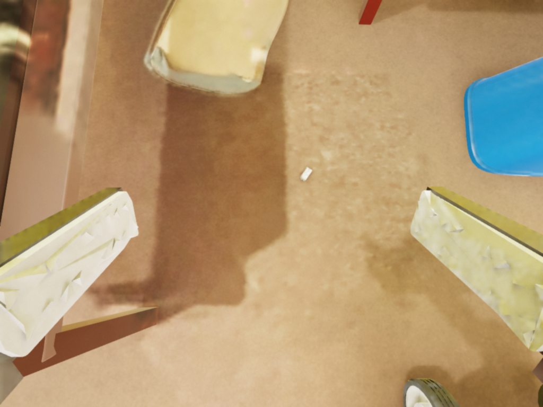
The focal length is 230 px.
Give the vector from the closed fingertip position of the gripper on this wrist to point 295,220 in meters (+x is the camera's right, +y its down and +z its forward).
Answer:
(0.061, 0.042, 0.544)

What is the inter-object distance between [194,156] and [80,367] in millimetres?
594

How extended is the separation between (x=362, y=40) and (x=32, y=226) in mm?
845

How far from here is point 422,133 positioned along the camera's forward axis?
2.099 feet

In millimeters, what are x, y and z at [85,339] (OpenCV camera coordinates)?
(-305, 224, 384)

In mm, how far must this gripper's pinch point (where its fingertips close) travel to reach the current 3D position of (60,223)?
51

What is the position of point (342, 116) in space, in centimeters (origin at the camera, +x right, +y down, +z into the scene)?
(19.7, -24.1, 64.8)

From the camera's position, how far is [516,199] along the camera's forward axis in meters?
0.616

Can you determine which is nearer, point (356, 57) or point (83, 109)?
point (83, 109)

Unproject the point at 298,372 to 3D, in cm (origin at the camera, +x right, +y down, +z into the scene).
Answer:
(6.5, 41.2, 57.1)

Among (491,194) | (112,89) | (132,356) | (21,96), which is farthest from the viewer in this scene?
(112,89)

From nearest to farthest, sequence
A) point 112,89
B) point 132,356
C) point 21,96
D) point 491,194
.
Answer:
1. point 21,96
2. point 132,356
3. point 491,194
4. point 112,89

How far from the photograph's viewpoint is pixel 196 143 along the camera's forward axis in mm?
643

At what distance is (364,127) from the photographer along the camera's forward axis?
643mm

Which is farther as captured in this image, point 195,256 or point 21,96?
point 195,256

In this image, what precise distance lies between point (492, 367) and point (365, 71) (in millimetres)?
823

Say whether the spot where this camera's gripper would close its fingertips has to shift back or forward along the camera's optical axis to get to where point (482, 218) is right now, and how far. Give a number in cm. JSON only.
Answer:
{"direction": "back", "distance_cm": 2.0}

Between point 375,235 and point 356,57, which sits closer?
point 375,235

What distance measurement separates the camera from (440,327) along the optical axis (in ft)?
1.902

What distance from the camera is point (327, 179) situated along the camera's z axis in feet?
2.058

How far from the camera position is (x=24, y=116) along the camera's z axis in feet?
1.178

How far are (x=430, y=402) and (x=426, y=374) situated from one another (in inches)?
5.83

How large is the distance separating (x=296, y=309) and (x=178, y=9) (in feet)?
2.909

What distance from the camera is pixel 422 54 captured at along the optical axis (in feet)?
2.190

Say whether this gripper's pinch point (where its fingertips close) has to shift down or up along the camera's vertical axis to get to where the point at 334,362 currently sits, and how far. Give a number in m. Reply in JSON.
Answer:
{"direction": "down", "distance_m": 0.386}

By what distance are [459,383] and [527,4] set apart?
41.84 inches

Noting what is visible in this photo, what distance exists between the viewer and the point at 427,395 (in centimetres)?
45.3
